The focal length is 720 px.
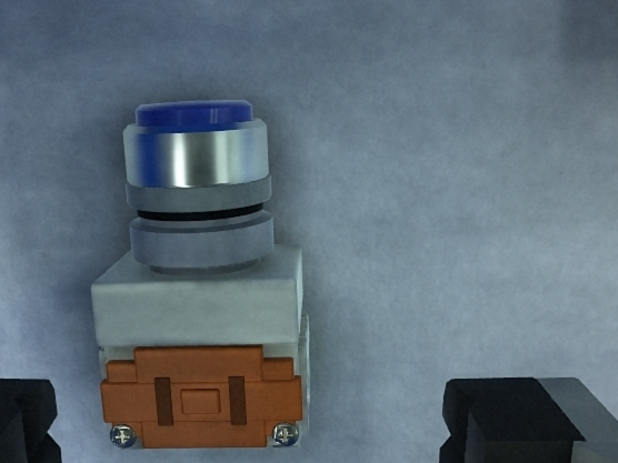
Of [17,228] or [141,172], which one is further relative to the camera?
[17,228]

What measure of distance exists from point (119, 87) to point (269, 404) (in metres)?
0.073

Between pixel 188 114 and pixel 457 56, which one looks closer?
pixel 188 114

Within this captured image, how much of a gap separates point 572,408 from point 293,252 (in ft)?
0.266

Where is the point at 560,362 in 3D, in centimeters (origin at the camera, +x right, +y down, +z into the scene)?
(5.7, 3.0, 16.4)

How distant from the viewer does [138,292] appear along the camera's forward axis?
130mm

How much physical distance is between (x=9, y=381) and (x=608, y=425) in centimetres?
6.4

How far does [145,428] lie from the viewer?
0.447ft

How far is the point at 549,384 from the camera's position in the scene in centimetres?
8.1

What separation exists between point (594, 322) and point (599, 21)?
64 millimetres

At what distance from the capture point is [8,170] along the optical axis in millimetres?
155

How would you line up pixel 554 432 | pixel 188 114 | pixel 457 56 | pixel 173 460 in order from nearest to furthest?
pixel 554 432, pixel 188 114, pixel 457 56, pixel 173 460

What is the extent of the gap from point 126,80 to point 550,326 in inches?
4.20

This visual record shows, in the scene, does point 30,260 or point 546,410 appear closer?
point 546,410

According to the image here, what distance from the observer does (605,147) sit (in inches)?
5.99

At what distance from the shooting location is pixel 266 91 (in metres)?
0.150

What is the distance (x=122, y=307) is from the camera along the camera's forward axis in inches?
5.15

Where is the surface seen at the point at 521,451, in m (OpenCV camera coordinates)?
(0.020, 0.021, 0.069)

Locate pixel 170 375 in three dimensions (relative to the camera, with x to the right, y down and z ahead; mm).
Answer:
(-26, 27, 134)

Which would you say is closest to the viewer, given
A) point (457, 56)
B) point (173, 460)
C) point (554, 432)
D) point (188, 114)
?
point (554, 432)

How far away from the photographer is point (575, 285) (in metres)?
0.159

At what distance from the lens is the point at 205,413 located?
5.29 inches

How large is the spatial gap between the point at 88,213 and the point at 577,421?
116 mm
